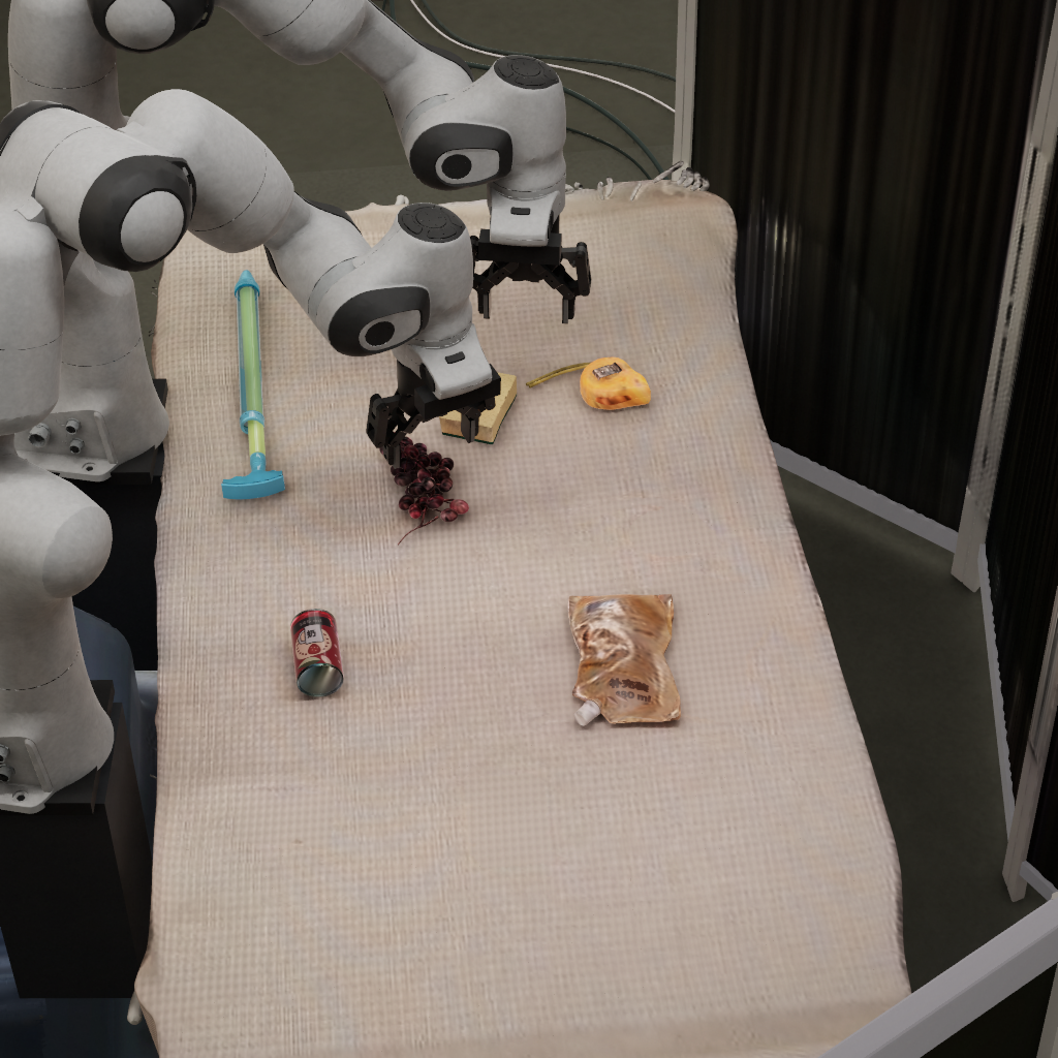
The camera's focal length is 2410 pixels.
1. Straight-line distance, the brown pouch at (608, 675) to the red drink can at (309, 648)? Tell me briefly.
Straight line: 1.0 ft.
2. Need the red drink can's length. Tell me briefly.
Around 0.3 ft, longest side.
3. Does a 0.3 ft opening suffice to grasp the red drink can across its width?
Yes.
